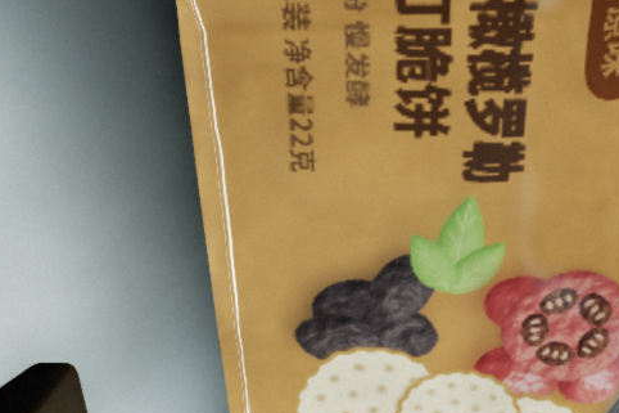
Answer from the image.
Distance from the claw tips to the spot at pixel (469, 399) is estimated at 1.3cm.
